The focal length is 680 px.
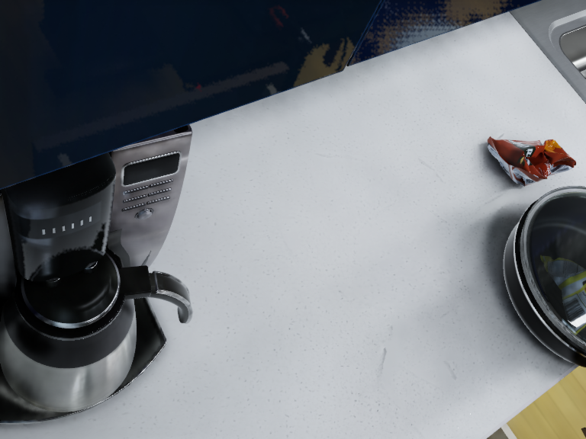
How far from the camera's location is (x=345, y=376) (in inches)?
34.08

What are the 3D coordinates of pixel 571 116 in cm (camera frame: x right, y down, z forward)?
(50.1, -18.6, 122.7)

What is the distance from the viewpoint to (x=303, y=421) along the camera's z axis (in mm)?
822

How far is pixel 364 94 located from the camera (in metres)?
1.103

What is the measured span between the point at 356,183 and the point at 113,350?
0.485 metres

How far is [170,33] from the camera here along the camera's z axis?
22.1 centimetres

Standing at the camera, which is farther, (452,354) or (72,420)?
(452,354)

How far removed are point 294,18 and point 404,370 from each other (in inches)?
27.92

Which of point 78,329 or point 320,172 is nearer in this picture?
point 78,329

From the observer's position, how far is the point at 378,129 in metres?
1.077

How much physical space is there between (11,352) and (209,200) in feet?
1.160

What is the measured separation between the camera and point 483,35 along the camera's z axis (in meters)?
1.261

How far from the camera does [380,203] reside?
1010mm

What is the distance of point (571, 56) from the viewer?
147.9 cm

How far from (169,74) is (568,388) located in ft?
6.599

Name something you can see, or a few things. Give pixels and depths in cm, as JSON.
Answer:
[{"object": "red chip bag", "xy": [529, 157], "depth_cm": 108.7}]

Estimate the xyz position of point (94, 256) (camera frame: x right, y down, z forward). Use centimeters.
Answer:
(-16.8, 3.1, 57.8)
